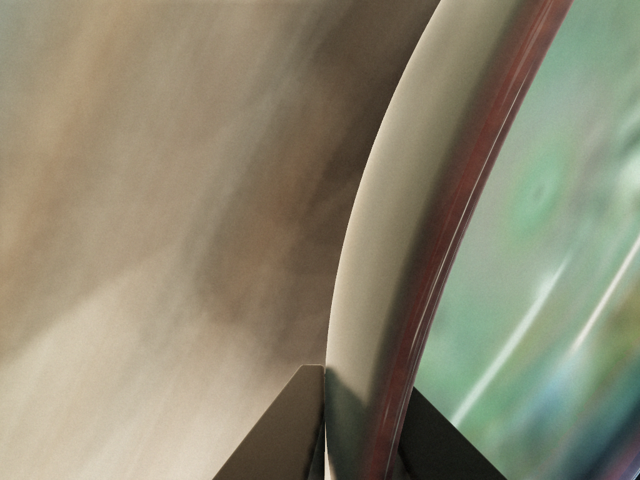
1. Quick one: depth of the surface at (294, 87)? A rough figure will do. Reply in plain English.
The camera is 12 centimetres from the surface at (294, 87).
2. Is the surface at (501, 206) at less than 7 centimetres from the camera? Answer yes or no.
No
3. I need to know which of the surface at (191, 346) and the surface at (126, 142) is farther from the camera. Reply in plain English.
the surface at (191, 346)
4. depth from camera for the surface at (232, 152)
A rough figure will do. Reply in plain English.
About 12 centimetres.
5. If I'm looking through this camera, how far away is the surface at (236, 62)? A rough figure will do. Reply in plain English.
Close to 11 centimetres.
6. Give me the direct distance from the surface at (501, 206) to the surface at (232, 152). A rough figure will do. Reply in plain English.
approx 7 centimetres
